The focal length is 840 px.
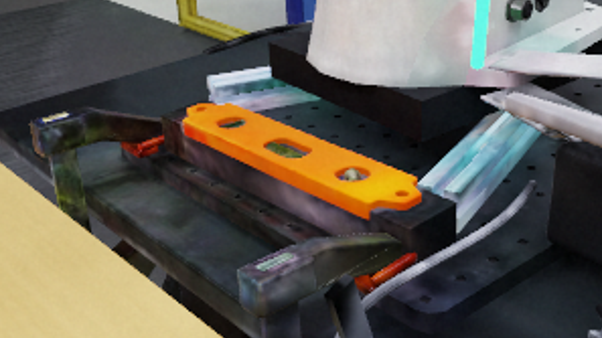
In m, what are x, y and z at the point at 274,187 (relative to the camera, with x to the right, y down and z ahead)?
(-0.015, 0.011, 0.489)

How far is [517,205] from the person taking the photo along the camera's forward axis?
1.467 feet

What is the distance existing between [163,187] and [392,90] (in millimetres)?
166

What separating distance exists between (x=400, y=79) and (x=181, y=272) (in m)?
0.173

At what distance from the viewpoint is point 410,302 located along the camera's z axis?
0.405m

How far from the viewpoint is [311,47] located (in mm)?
559

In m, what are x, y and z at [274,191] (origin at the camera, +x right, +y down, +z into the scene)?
(-0.015, 0.013, 0.490)

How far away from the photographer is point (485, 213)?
47.9 centimetres

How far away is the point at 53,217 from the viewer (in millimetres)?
494

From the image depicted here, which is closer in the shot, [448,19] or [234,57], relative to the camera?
[448,19]

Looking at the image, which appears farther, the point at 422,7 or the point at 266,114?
the point at 266,114

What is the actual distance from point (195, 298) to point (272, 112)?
149mm

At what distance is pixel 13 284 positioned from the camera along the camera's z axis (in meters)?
0.434

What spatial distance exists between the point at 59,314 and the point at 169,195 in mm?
152

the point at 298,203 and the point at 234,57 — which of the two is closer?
the point at 298,203

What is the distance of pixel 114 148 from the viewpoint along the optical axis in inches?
24.35

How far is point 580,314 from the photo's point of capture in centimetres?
40.8
